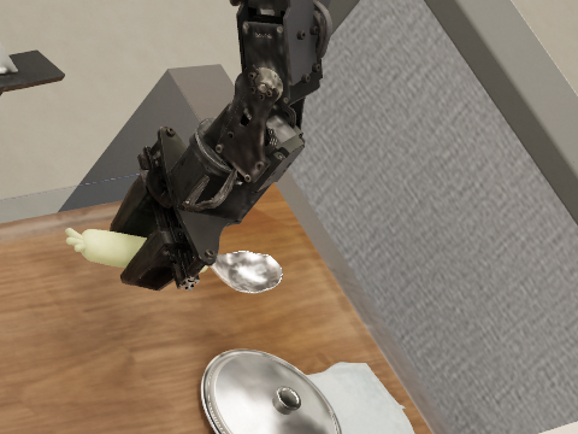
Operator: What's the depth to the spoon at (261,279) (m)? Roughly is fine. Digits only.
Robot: 1.9
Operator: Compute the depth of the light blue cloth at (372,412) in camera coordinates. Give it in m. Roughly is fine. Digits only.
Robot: 1.9
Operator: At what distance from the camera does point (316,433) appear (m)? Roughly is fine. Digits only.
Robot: 1.8
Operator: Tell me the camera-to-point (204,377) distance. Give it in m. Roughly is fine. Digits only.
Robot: 1.8
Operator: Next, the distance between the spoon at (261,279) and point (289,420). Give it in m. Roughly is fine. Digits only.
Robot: 0.1
